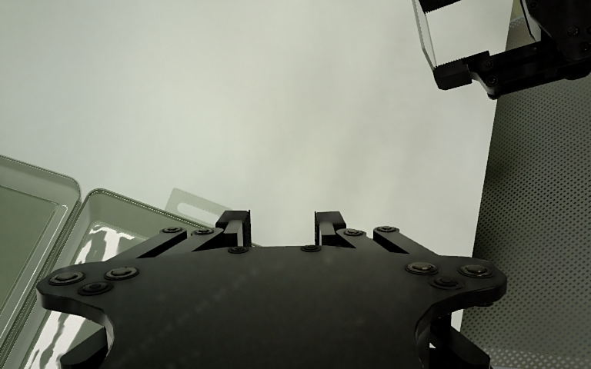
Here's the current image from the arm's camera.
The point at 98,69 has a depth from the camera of 13in.
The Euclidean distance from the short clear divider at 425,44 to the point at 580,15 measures 3in.
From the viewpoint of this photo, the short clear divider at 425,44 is 10in away.
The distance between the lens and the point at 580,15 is 9in.
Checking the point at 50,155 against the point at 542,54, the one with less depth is the point at 542,54.
